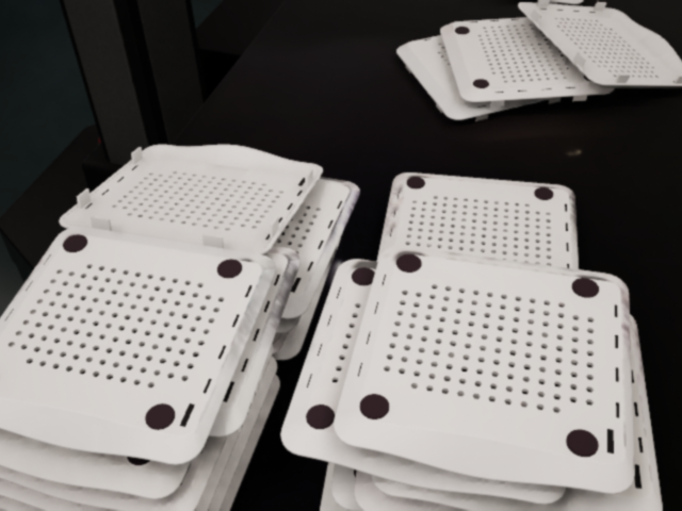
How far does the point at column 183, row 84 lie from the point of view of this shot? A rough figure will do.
42 inches
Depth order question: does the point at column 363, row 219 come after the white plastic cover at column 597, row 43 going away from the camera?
Nope
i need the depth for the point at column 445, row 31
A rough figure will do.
23 inches
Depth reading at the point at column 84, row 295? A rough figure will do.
13 inches
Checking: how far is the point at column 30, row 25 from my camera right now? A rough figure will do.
86 inches
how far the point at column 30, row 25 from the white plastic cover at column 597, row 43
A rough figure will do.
79 inches
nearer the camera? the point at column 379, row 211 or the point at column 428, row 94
The point at column 379, row 211
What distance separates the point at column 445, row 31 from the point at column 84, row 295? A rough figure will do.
14 inches
